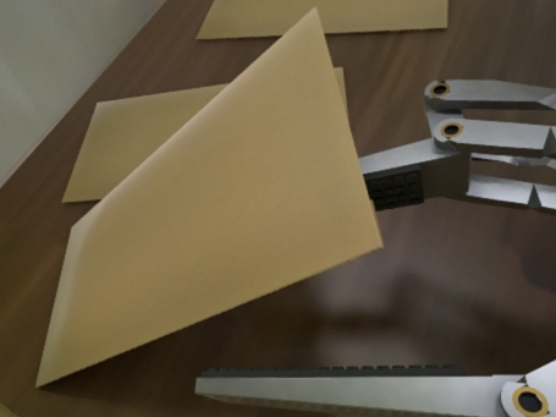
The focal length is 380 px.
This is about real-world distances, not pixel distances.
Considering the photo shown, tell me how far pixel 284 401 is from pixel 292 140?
81 millimetres

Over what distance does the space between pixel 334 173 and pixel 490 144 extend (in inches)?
1.79

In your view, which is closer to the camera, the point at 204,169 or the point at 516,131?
the point at 516,131

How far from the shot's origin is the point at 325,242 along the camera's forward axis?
105mm

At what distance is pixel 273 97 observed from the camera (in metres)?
0.150

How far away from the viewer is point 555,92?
122mm

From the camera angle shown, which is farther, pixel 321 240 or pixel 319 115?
pixel 319 115

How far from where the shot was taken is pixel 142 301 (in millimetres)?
155

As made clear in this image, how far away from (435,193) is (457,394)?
72mm

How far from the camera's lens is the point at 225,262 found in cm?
12.9

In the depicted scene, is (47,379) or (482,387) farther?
(47,379)

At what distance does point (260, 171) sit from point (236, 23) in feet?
0.909

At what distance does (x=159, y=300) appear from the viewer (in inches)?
5.79

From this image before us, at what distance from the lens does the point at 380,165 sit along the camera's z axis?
0.437ft

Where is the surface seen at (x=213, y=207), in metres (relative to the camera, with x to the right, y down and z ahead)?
(-0.026, 0.000, 0.148)

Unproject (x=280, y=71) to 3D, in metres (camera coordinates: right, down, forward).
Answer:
(0.000, -0.053, 0.153)

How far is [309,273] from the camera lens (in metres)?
0.104
